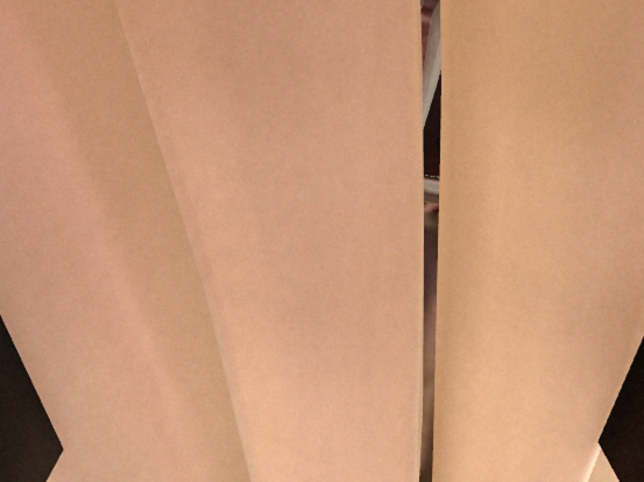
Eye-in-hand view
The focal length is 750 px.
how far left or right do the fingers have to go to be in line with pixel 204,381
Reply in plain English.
Probably 1.5 cm left.

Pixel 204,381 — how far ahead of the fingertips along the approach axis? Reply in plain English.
Still 1.0 cm.

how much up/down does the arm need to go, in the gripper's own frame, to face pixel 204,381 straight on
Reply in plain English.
Moving 1.4 cm down aligns it.

